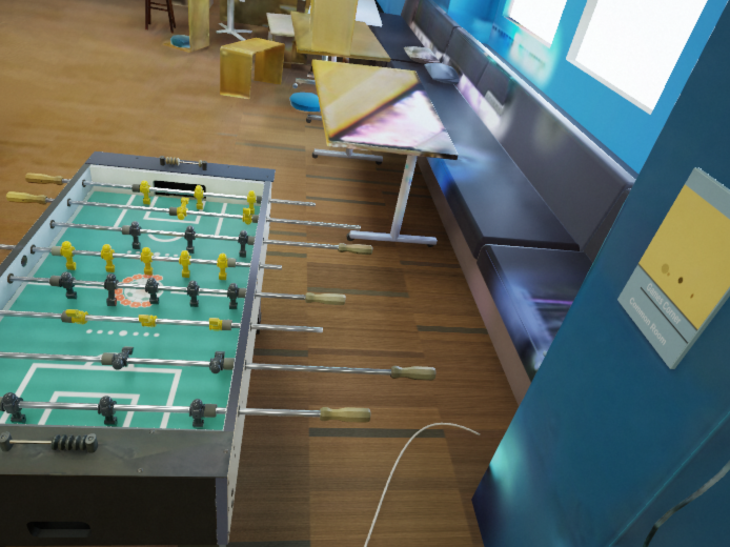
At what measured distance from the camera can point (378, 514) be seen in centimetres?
196.0

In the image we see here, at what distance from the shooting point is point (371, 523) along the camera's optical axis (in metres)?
1.930

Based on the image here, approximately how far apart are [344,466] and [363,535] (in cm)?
28.5

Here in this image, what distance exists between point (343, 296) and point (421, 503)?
0.964 m

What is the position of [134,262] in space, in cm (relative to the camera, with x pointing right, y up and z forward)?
(-79.5, 3.8, 175.6)

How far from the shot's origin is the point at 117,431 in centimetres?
111.8

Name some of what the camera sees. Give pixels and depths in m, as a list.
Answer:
- foosball goalie rod (136,188): 1.986 m

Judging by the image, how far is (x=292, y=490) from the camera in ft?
6.507

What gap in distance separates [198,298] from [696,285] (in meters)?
1.366

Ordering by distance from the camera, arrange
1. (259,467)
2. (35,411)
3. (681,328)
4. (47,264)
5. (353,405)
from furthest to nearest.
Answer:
1. (353,405)
2. (259,467)
3. (47,264)
4. (35,411)
5. (681,328)

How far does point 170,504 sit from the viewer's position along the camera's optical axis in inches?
44.23

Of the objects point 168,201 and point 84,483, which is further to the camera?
point 168,201

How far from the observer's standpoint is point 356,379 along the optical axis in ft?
8.143

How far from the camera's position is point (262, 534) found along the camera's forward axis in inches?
72.23

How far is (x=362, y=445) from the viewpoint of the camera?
219.2cm

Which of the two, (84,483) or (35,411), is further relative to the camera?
(35,411)

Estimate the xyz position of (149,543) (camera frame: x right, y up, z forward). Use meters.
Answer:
(-0.510, -0.639, 1.218)

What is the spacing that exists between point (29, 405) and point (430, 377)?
3.233 feet
